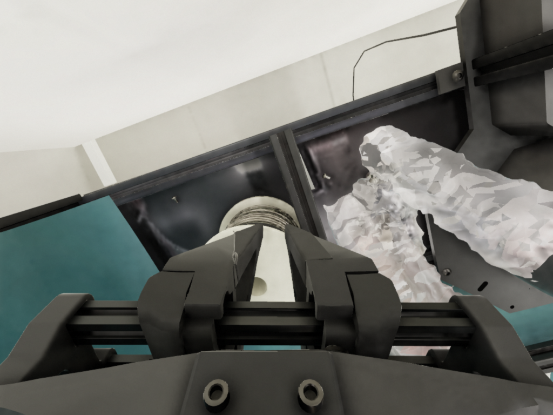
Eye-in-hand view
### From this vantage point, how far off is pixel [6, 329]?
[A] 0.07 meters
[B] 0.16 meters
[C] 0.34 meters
B

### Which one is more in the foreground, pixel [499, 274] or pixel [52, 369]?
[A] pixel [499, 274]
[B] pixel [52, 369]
B

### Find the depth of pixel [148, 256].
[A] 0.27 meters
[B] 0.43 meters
A

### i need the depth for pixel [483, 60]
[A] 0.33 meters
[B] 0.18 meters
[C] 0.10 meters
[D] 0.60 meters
B

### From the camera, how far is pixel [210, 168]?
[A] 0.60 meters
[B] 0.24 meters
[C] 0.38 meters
B

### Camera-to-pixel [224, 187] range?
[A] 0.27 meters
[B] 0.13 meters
A

